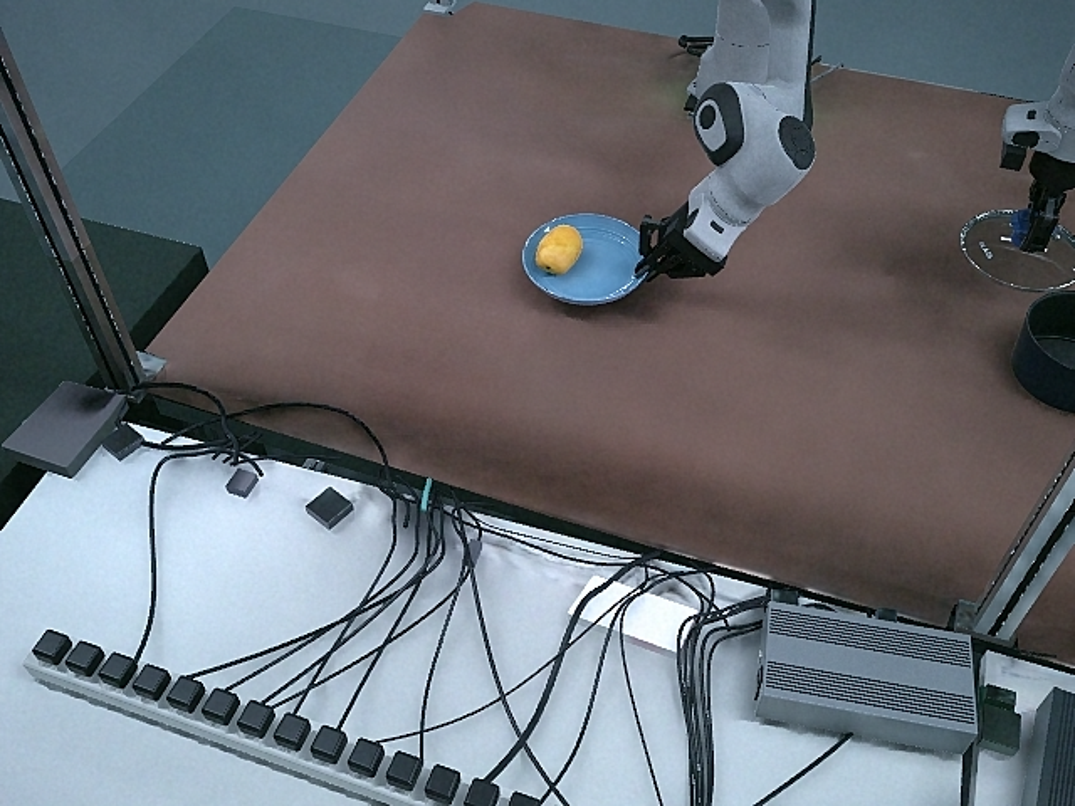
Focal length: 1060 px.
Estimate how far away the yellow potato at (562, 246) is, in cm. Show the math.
True size ≈ 8.4 cm
Edges: (541, 268), (578, 231)
Apparent size = sqrt((578 - 541)^2 + (268 - 231)^2) = 52 px
Depth = focal length * true size / apparent size = 1060 * 8.4 / 52 = 171.2 cm
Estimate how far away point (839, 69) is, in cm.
207.0
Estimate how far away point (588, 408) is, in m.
1.494
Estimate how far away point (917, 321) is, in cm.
160.6
